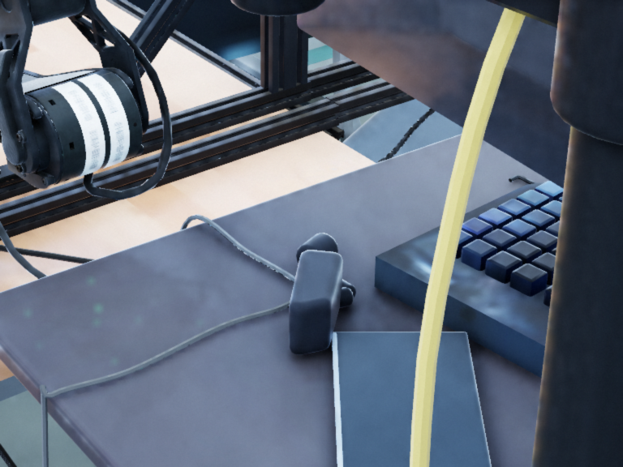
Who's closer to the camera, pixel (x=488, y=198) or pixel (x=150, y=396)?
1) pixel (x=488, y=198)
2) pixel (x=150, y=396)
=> 2
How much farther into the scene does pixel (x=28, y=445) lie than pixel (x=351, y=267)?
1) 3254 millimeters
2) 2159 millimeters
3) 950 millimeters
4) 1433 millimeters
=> 4
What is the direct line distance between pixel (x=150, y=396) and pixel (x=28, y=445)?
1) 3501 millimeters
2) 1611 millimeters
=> 2
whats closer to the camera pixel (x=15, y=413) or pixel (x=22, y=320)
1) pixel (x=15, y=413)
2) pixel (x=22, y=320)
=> 2
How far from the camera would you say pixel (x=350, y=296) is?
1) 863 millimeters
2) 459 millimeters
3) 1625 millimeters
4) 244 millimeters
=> 1
